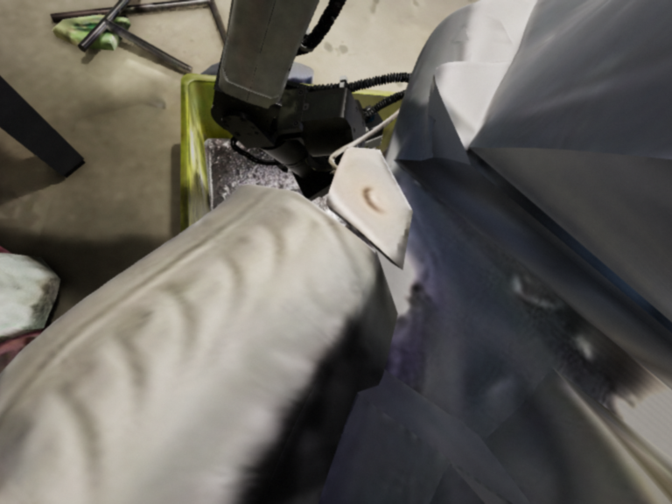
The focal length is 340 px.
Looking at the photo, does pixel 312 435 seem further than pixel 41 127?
No

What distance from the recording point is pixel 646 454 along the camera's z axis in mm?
124

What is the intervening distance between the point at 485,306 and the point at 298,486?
110 mm

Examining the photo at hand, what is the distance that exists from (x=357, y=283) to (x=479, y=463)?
7.7cm

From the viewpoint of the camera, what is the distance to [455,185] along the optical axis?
0.121m

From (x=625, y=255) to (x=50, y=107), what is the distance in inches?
30.95

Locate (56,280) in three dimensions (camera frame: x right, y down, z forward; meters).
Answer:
(-0.408, 0.042, 0.504)

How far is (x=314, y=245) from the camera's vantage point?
0.080 meters

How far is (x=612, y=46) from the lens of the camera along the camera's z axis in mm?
53

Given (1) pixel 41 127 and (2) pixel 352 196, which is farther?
(1) pixel 41 127

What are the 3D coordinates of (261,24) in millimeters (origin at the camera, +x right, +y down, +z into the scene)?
(-52, -158, 236)

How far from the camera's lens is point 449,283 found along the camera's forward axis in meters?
0.147

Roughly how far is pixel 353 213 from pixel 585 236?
6.1 centimetres

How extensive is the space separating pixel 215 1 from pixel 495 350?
0.846 meters

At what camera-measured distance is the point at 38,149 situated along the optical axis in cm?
48.3

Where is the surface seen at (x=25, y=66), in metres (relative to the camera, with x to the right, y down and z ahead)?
(-0.526, -0.314, 0.587)

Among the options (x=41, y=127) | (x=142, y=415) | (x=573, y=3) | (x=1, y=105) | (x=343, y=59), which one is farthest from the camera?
(x=343, y=59)

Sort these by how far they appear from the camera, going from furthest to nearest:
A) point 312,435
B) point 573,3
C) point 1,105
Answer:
point 1,105 > point 573,3 > point 312,435

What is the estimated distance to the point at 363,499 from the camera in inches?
3.35

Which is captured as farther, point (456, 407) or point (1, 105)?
point (1, 105)

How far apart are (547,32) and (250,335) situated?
0.140 meters

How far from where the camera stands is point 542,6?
0.462 ft

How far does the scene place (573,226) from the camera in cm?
8.6
